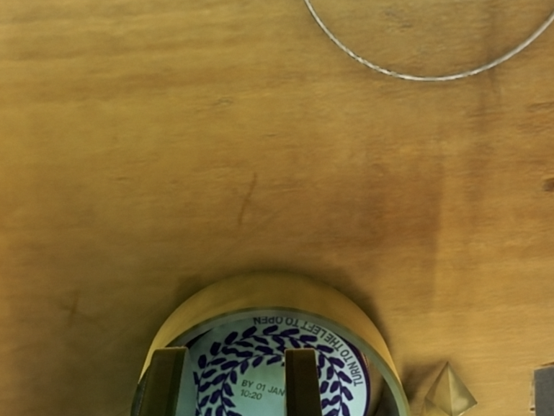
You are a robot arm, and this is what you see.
<question>is the thin ring at (x=385, y=71) more distant from the lens than the spot at (x=508, y=363)
Write 1 for yes and 0 for no.</question>
<answer>0</answer>
<question>What's the camera's distance to the tape roll at (x=325, y=305)? Measure in metres. A rough figure will do. Just the number.</question>
<answer>0.16</answer>
<question>Which one is farther, camera-wise: the spot at (x=457, y=357) or the spot at (x=307, y=88)?</question>
<answer>spot at (x=457, y=357)</answer>
<question>what is distance of the spot at (x=127, y=54) to the camera
Measure in metres. A rough figure will do. Just the number.</question>
<answer>0.15</answer>
<question>Work out how far the spot at (x=510, y=130) is from the camera's viewpoint. Measure in metres. A rough figure will do. Just the number.</question>
<answer>0.16</answer>
<question>From where this photo was taken, how far away is the spot at (x=424, y=286)? Measure in metres. A rough figure will do. Just the number.</question>
<answer>0.18</answer>
<question>In three-dimensional space, how far apart are the tape roll at (x=325, y=305) and the spot at (x=424, y=286)? Measure in metres. A rough figure will do. Just the number.</question>
<answer>0.04</answer>
